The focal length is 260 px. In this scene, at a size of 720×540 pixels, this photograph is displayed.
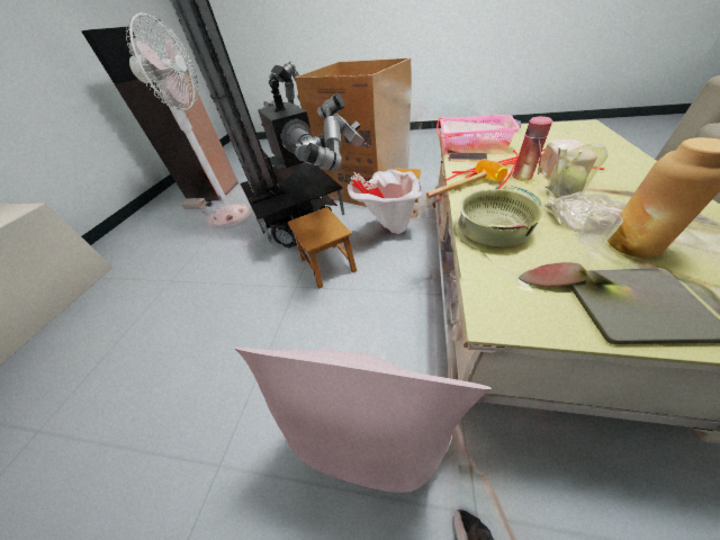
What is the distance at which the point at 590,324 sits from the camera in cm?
58.2

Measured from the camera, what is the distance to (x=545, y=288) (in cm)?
66.3

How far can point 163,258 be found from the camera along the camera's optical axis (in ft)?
5.772

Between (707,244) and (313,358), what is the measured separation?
42.05 inches

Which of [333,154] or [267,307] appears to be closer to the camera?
[333,154]

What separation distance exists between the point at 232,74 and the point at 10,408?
169.5 centimetres

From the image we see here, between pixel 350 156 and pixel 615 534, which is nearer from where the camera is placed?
pixel 615 534

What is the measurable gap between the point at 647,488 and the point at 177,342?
5.833 ft

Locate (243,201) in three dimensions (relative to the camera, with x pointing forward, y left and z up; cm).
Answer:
(220.5, 97.3, 56.9)

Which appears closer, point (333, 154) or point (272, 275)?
point (333, 154)

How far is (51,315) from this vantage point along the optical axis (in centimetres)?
144.9

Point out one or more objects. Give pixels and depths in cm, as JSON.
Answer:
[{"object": "standing fan", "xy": [154, 72], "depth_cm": 139.3}, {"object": "pink cushion", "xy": [394, 435], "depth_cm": 50.9}, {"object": "dark grey flat slab", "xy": [659, 296], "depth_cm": 59.3}, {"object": "pink plastic basket", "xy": [464, 140], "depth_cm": 121.6}, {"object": "green colander", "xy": [487, 222], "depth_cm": 86.4}, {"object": "orange-brown bottle", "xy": [657, 219], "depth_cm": 62.6}]

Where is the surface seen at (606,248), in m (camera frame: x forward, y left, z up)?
(0.738, -0.691, 0.061)

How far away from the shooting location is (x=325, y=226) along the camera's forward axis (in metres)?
1.343

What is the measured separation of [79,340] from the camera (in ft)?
4.382

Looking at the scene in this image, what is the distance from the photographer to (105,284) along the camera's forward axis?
1632 millimetres

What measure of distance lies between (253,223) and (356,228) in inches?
30.93

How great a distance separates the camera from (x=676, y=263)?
26.52 inches
